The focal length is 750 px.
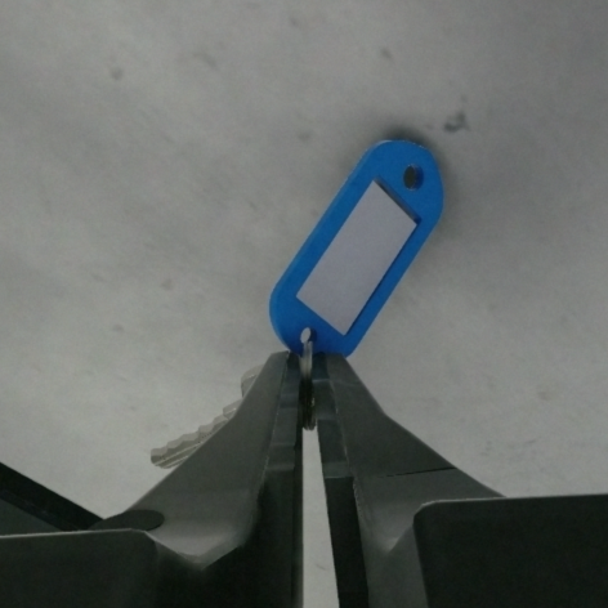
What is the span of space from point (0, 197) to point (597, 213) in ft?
0.46

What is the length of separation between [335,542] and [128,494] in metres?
0.22

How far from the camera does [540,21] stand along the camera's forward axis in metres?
0.13

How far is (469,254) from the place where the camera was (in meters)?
0.17

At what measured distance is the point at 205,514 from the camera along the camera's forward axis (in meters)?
0.08

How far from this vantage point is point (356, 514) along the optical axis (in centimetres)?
8.7

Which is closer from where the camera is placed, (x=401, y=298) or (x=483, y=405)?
(x=401, y=298)

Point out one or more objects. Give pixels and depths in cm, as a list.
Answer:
- blue keyring accessory [340,289]: 14.8 cm

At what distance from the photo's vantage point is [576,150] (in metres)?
0.15

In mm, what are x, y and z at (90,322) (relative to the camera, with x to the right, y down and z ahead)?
(-61, 5, 215)

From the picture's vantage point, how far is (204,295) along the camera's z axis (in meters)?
0.20

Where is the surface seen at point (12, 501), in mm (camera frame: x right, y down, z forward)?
(-121, 82, 311)

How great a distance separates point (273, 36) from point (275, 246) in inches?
2.15

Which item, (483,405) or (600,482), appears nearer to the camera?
(483,405)

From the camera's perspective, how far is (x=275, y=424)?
0.353 feet

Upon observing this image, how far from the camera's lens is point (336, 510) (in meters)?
0.09

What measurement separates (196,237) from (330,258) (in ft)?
0.16
